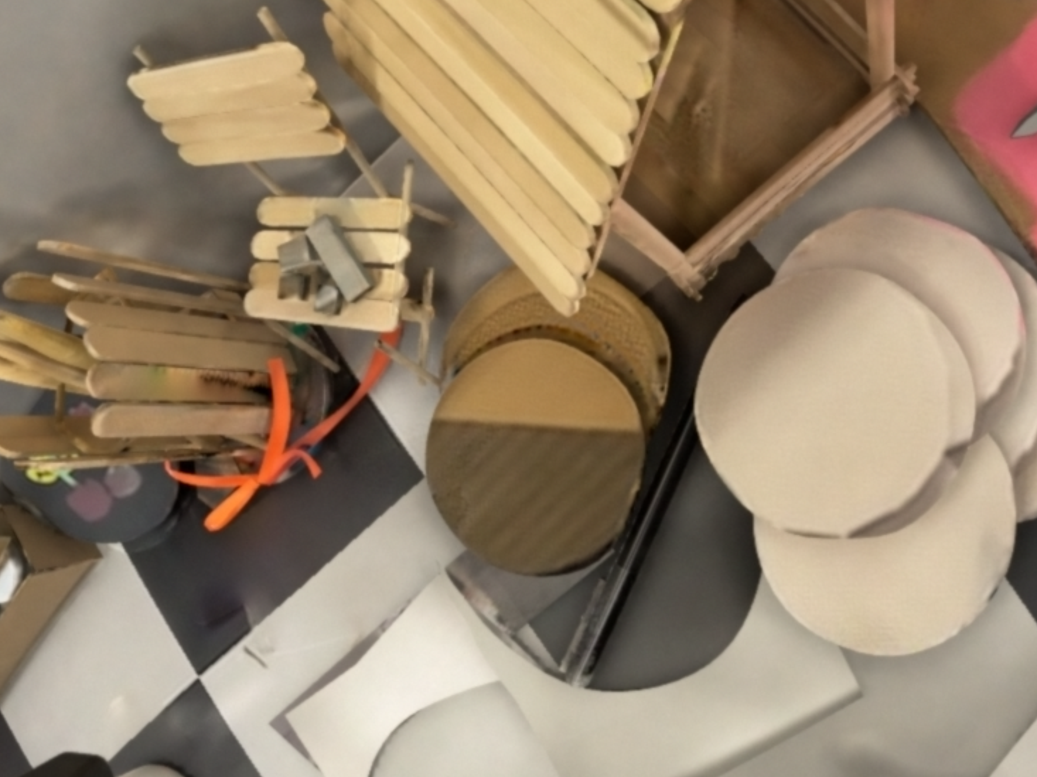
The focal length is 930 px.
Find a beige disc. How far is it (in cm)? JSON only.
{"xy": [866, 446], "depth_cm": 25.4}
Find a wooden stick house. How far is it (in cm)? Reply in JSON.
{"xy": [603, 129], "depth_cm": 16.5}
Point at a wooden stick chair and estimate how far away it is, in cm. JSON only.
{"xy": [197, 112], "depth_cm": 22.5}
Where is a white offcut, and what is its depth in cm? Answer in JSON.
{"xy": [773, 695], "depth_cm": 29.5}
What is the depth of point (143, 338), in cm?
25.1
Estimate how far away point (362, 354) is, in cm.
33.1
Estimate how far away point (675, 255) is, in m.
0.246
